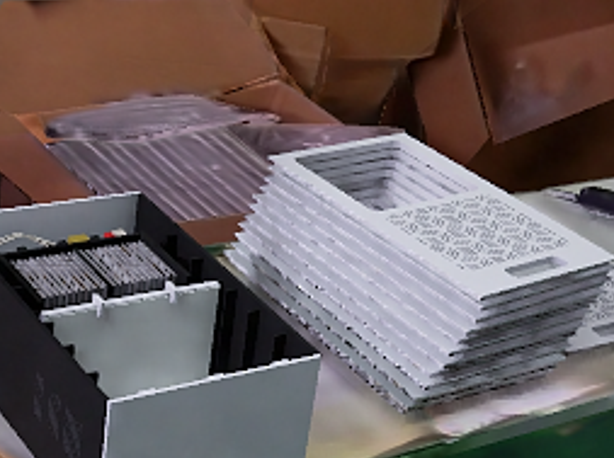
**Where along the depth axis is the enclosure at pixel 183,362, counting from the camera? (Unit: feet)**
around 4.6 ft

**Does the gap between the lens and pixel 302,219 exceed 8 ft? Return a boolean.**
false

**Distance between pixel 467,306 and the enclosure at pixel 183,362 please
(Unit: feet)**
around 0.9 ft

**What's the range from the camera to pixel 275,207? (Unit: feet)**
around 5.4 ft

